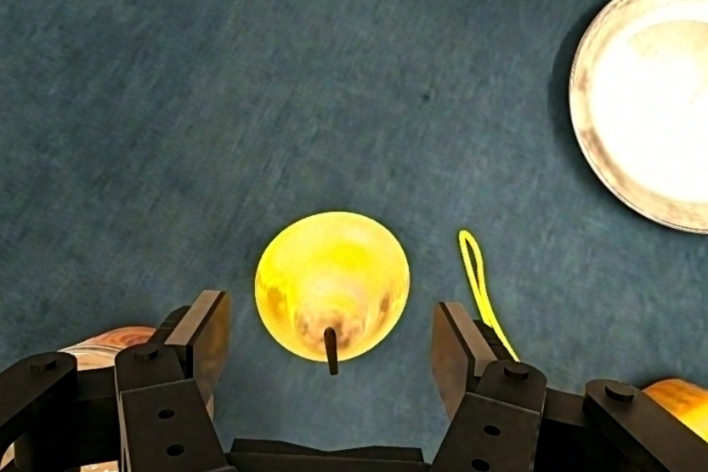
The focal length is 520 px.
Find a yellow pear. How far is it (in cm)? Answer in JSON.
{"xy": [342, 267], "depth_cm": 19.9}
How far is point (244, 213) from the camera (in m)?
0.275
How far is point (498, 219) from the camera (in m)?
0.273
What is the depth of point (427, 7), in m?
0.285
